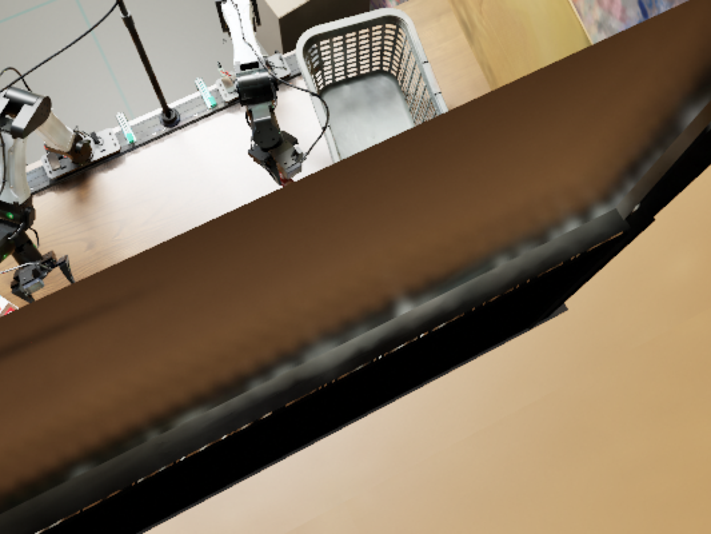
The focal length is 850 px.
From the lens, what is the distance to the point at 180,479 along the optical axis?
202.7 centimetres

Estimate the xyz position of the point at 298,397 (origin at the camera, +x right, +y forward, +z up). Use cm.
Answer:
(-12.0, 179.4, -27.3)

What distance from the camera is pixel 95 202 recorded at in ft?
7.498

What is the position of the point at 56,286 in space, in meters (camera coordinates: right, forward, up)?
(-0.771, 2.223, -0.050)

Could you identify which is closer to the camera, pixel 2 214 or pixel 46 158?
pixel 2 214

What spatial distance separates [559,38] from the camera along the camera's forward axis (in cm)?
187.8

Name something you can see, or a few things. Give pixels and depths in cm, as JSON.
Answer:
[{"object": "gray plastic basket", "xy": [355, 130], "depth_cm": 232.1}]

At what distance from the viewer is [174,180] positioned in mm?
2304

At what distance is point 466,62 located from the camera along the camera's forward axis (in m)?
2.412

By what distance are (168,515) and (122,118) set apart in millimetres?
1287

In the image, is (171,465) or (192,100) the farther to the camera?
(192,100)

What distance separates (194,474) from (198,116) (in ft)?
3.113

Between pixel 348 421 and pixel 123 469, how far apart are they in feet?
3.879

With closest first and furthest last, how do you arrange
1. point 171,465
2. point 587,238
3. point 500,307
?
point 171,465 < point 587,238 < point 500,307

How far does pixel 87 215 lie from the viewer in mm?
2275

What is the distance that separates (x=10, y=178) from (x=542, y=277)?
1.208 m

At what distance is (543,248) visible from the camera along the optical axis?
188.8cm

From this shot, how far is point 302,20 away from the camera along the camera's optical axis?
114.37 inches
